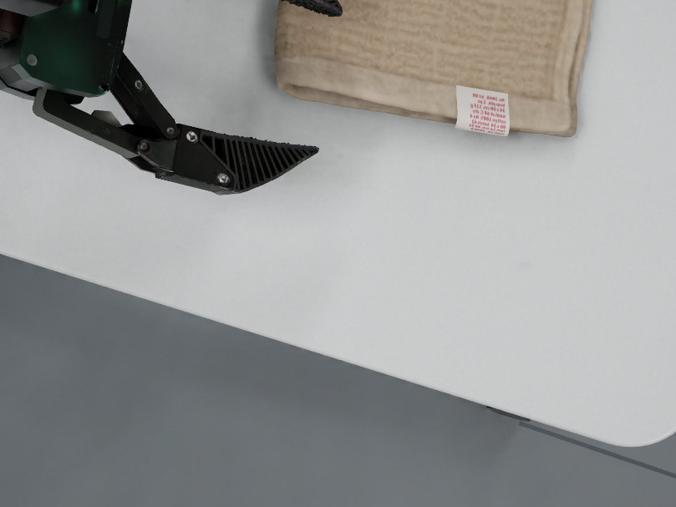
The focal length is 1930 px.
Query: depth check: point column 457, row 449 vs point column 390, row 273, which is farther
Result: point column 457, row 449
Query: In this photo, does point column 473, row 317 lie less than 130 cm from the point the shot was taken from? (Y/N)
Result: Y
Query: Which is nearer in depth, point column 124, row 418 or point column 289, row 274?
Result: point column 289, row 274
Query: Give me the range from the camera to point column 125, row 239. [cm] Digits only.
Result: 100.6
